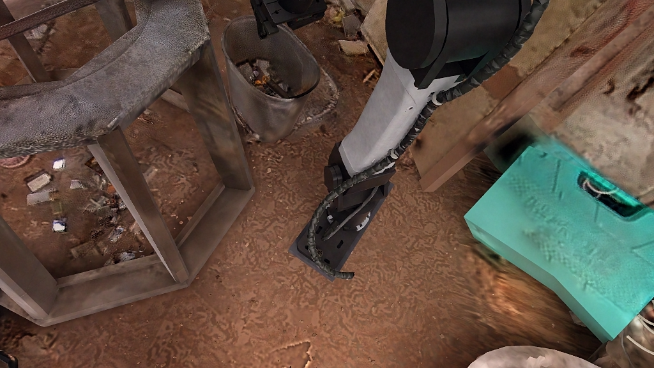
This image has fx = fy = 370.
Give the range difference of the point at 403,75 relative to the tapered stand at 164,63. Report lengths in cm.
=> -6.5
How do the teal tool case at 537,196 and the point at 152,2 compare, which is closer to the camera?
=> point at 152,2
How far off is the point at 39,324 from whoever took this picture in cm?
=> 53.7
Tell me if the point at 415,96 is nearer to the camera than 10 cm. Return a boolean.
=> false
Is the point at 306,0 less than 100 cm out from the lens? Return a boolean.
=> true
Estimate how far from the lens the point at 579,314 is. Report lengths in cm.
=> 67.5
